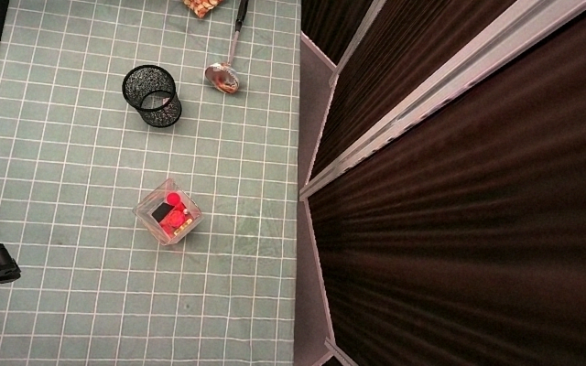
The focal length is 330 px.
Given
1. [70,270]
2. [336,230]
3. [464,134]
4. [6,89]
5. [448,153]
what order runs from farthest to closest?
[336,230], [6,89], [70,270], [448,153], [464,134]

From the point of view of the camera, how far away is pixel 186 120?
69.1cm

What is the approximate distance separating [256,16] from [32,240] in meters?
0.644

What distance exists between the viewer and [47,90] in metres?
0.656

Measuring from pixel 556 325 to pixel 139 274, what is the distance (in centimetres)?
62.6

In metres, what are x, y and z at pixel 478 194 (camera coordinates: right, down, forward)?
(0.236, 0.015, 0.423)

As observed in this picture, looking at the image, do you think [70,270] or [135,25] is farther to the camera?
[135,25]

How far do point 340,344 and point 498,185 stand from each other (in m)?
1.003

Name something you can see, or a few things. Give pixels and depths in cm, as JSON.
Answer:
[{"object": "black mesh pen holder", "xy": [166, 105], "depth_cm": 59.3}, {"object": "silver ladle", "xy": [218, 74], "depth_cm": 70.3}]

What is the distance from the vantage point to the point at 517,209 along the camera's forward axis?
370 mm

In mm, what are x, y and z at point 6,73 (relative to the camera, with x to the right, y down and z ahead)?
(-559, -214, 650)

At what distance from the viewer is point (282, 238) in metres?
0.678

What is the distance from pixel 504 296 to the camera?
412 millimetres

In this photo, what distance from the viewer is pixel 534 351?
38.1 cm

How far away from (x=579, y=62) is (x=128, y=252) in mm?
691

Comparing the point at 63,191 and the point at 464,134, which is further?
the point at 63,191

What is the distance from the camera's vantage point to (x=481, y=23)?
40.3 centimetres

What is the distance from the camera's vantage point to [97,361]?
585mm
